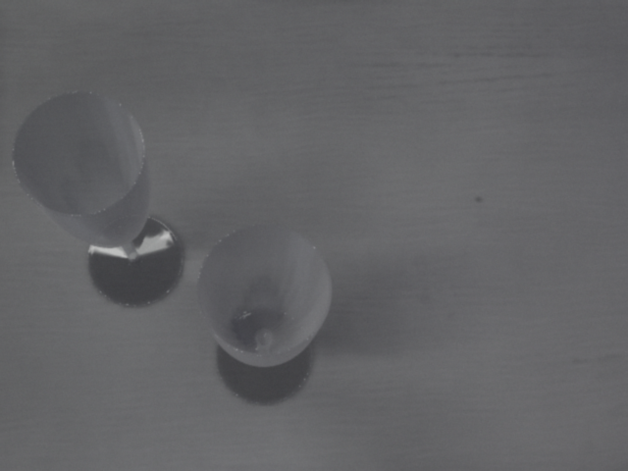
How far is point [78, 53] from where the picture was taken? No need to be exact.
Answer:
68 cm
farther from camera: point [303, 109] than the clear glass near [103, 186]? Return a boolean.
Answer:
true
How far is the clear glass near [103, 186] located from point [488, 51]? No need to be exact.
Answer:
27 cm
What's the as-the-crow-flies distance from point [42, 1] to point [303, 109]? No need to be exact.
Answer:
18 cm
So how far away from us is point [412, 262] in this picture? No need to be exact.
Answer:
66 cm
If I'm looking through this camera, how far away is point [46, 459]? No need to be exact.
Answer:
62 cm
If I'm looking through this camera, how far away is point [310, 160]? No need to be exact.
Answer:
67 cm
